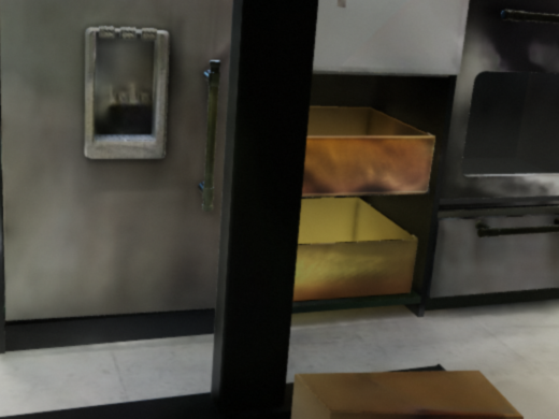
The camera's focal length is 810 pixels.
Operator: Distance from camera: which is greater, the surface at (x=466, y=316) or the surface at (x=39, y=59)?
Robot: the surface at (x=466, y=316)
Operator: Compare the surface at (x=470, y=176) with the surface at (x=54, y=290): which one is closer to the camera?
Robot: the surface at (x=54, y=290)
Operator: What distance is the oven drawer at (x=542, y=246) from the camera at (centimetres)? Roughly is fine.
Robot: about 141 centimetres
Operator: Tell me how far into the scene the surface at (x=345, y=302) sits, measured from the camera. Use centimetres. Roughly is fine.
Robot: about 131 centimetres
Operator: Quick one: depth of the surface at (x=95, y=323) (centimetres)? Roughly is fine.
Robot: about 118 centimetres
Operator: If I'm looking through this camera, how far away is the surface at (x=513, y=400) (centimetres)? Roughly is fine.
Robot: about 113 centimetres
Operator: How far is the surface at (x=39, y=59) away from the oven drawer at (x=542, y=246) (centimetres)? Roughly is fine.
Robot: about 89 centimetres
